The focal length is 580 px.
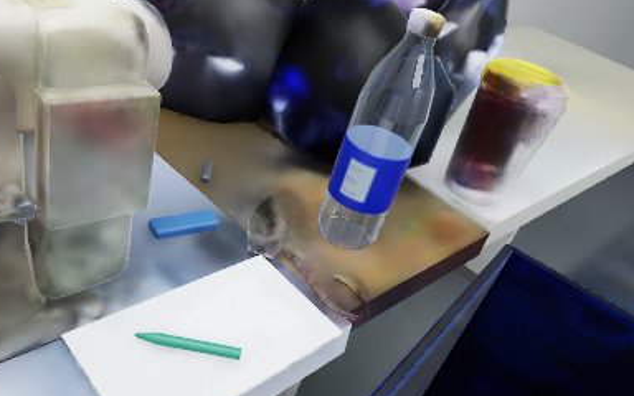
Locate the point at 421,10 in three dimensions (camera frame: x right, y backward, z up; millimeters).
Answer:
(86, -510, 155)

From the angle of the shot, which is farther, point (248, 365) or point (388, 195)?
point (388, 195)

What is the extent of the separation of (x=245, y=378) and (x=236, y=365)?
1.3cm

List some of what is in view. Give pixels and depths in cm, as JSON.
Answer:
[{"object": "sewing machine lever", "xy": [4, 207], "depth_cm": 33.3}, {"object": "brown jar", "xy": [497, 146], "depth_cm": 71.0}, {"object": "clear water bottle", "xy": [382, 165], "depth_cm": 54.4}, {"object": "white rectangular block", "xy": [266, 339], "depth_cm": 45.7}]

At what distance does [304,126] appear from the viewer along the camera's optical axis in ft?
2.38

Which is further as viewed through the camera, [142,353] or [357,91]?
[357,91]

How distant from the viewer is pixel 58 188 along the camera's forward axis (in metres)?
0.35

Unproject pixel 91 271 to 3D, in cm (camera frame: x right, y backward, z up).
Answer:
(-17.5, -43.4, -5.7)

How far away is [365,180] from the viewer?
1.815 ft

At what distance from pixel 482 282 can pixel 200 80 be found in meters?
0.42

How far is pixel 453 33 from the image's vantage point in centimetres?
81.0

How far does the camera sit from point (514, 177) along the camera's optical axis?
73.9cm

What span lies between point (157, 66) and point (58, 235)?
0.14 m

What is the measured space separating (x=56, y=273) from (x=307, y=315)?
207 mm

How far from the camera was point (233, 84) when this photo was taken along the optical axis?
0.73 metres

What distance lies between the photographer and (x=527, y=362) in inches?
32.66

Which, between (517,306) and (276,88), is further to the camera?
(517,306)

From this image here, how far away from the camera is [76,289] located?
0.43 metres
